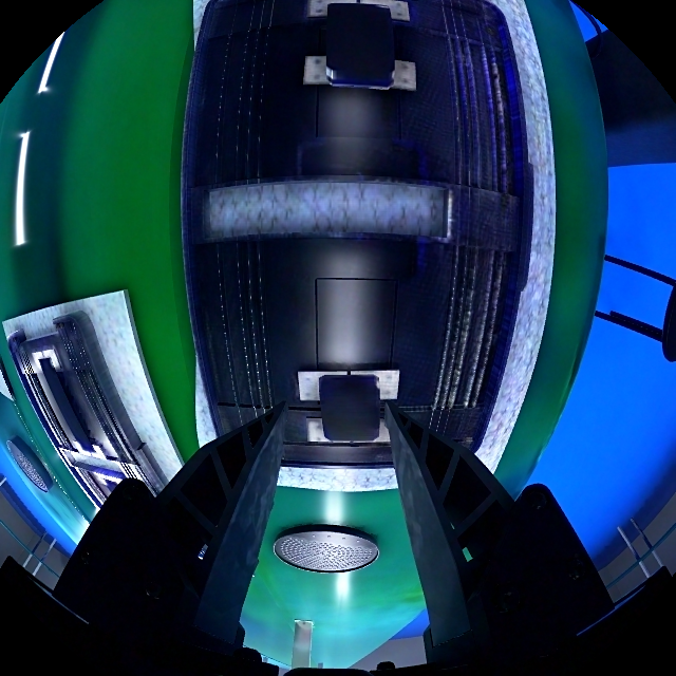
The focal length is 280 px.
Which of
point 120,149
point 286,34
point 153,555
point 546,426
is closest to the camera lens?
point 153,555

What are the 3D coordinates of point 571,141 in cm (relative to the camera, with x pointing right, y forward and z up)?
(13.7, 9.6, 11.5)

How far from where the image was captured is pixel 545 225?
0.11 m

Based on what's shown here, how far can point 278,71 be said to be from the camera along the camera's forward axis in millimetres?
86

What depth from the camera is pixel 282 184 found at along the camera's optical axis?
4.35 inches

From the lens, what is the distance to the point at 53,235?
4.69 inches

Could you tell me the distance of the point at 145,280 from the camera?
134 millimetres

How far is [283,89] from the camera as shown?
90 mm

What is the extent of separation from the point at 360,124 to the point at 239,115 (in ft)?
0.18

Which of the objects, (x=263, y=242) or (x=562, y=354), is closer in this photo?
(x=263, y=242)

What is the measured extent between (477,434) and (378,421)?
6.7cm

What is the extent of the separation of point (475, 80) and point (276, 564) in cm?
42.7

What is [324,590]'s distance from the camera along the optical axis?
10.65 inches

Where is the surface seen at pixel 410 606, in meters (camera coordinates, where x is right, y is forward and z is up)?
(0.122, 0.314, -0.455)

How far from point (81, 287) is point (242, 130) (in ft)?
0.48

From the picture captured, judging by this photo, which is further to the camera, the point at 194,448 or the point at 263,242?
the point at 194,448

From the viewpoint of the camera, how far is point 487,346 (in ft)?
0.43
